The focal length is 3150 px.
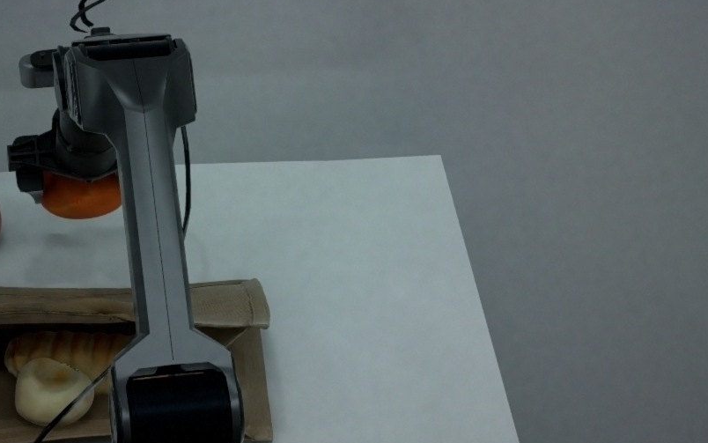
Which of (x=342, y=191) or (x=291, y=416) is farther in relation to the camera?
(x=342, y=191)

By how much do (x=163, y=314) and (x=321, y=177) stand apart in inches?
29.50

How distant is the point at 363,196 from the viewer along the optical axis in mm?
3091

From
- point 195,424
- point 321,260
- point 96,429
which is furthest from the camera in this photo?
point 321,260

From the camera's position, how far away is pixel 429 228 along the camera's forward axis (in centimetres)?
304.3

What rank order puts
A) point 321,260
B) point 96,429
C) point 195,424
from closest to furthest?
1. point 195,424
2. point 96,429
3. point 321,260

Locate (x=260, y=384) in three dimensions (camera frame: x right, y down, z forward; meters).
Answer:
(-0.084, 0.145, 2.812)

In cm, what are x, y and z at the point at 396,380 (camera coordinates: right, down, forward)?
(3.8, 14.3, 282.5)

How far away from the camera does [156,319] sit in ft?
7.835

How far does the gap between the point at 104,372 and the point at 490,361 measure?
455 millimetres

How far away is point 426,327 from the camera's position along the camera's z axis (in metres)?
2.899

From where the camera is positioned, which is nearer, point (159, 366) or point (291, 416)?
point (159, 366)

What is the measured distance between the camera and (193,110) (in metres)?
2.468

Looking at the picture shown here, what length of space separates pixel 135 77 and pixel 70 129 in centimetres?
36.3

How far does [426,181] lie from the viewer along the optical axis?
311.6 centimetres

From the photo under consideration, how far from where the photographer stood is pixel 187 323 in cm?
239.1

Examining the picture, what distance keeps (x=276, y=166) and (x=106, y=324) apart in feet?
1.140

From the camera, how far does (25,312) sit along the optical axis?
2687 mm

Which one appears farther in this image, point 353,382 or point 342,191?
point 342,191

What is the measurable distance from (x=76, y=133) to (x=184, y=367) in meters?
0.448

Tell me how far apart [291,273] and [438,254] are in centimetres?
14.5

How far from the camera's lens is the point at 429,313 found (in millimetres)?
2917

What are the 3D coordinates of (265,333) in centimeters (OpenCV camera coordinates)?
(-8.1, 10.3, 288.8)
